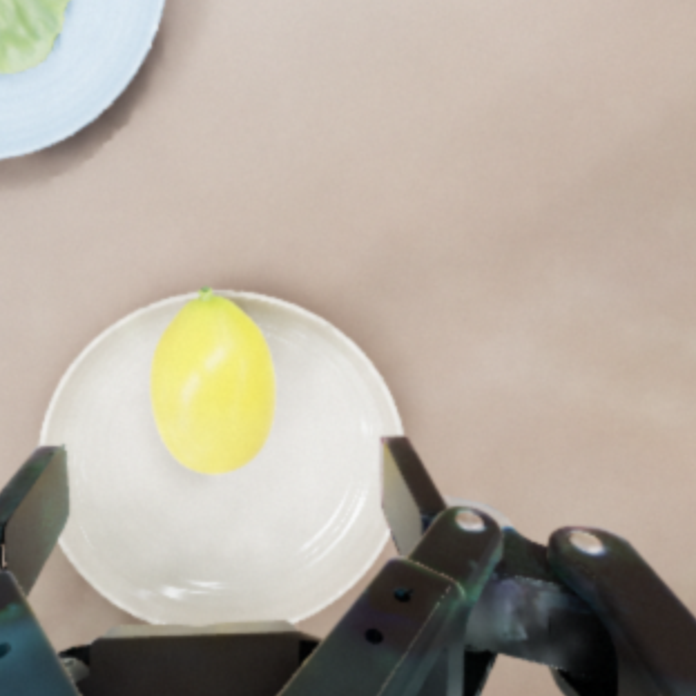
What's the camera-distance offset of the point at (295, 228) beyond the point at (34, 523)? (in inches)
approximately 7.0 inches

please estimate depth for the point at (76, 47)
(in inches)
approximately 9.6 inches

Find the depth of the point at (565, 201). (in inches)
approximately 12.6 inches

Could you work out the distance between the point at (295, 228) and the yellow lemon at (188, 373)? (in inches)
approximately 4.2 inches

